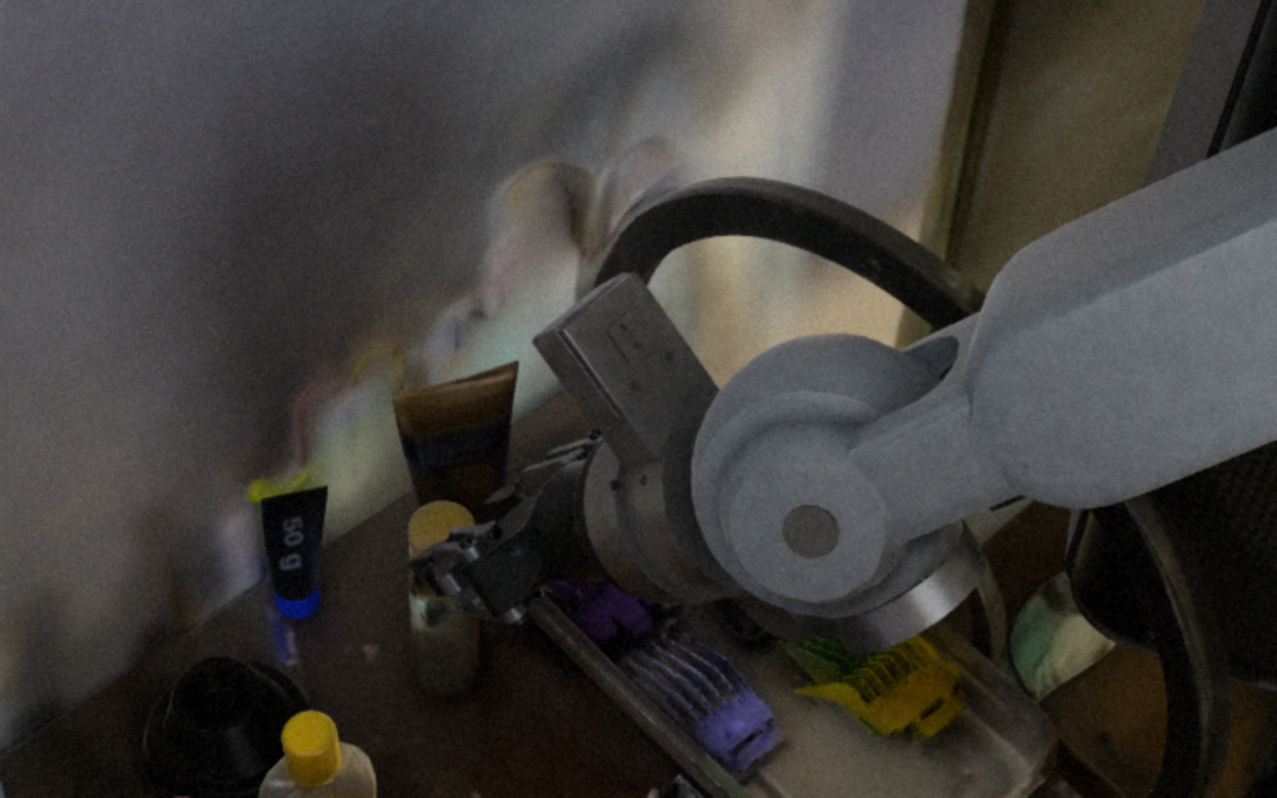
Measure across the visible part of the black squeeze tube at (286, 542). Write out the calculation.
Actual span ~ 2.7 cm
Edge pixels: (264, 542), (320, 542)
Span in the image = 320 - 264 = 56 px
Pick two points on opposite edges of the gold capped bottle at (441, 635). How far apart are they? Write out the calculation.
Actual span ~ 3.2 cm
Edge pixels: (411, 635), (478, 635)
Span in the image = 478 - 411 = 67 px
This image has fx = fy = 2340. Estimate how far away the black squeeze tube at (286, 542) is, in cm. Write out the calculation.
Distance = focal length * actual span / span in the image = 2340 * 2.7 / 56 = 112.8 cm
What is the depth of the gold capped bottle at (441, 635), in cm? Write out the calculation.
Distance = focal length * actual span / span in the image = 2340 * 3.2 / 67 = 111.8 cm
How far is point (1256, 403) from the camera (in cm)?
71.2
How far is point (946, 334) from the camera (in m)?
0.81
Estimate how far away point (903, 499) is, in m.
0.76
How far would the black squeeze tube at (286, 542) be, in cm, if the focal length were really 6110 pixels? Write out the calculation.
Distance = focal length * actual span / span in the image = 6110 * 2.7 / 56 = 294.6 cm
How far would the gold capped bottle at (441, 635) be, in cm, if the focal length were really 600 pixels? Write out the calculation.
Distance = focal length * actual span / span in the image = 600 * 3.2 / 67 = 28.7 cm
